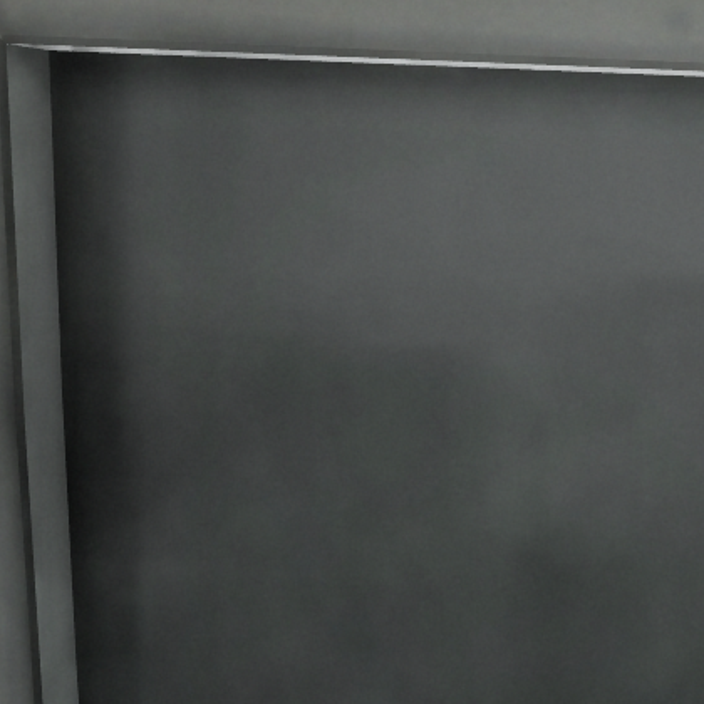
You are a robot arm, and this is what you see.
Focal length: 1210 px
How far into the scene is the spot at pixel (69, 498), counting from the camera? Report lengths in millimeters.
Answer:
157 millimeters
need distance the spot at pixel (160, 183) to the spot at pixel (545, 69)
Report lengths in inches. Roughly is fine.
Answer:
2 inches
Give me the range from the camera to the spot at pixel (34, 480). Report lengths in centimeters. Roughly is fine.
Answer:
14 centimeters
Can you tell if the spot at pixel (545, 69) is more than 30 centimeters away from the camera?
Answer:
no
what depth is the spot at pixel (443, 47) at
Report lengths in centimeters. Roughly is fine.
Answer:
13 centimeters
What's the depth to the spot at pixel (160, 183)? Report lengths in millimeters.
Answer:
149 millimeters
